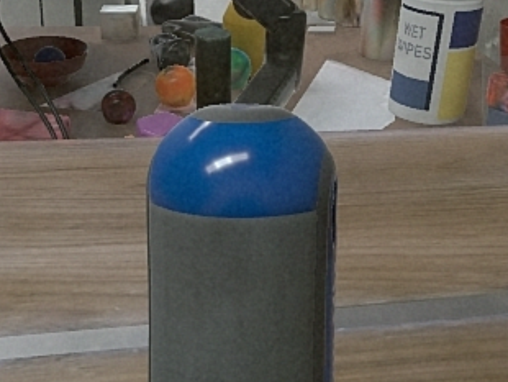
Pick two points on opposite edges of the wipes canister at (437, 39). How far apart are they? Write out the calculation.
Real size: about 10.4 cm
Endpoints: (396, 34), (476, 45)
Apparent size = sqrt((476 - 396)^2 + (45 - 34)^2) = 81 px
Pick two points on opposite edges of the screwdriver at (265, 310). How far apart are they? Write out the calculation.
Real size: about 3.1 cm
Endpoints: (149, 310), (333, 310)
Apparent size = 333 - 149 = 184 px
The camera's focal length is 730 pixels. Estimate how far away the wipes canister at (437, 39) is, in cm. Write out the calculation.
Depth = focal length * real size / apparent size = 730 * 10.4 / 81 = 93.7 cm
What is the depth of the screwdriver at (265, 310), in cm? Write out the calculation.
Depth = focal length * real size / apparent size = 730 * 3.1 / 184 = 12.3 cm
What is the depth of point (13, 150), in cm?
60.5
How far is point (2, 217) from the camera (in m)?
0.508
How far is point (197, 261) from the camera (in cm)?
11.5
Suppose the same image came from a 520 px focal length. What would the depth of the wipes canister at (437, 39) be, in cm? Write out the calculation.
Depth = focal length * real size / apparent size = 520 * 10.4 / 81 = 66.8 cm
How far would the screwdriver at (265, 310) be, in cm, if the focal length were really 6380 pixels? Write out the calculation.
Depth = focal length * real size / apparent size = 6380 * 3.1 / 184 = 107.5 cm
